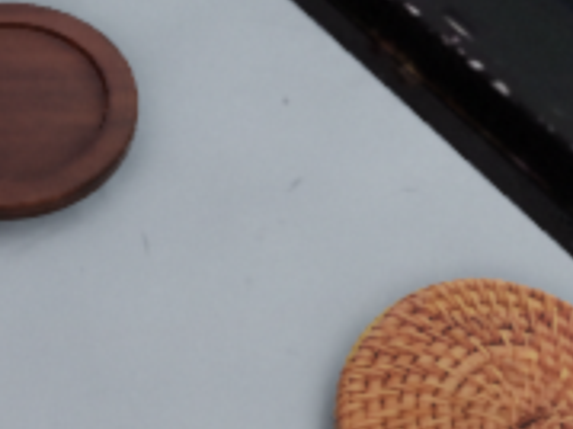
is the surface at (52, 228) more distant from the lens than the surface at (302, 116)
no
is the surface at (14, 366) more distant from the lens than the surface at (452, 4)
no
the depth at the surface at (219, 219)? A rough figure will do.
~0.31 meters
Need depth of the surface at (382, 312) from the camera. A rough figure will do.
~0.30 meters
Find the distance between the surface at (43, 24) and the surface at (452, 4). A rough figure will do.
~0.16 meters
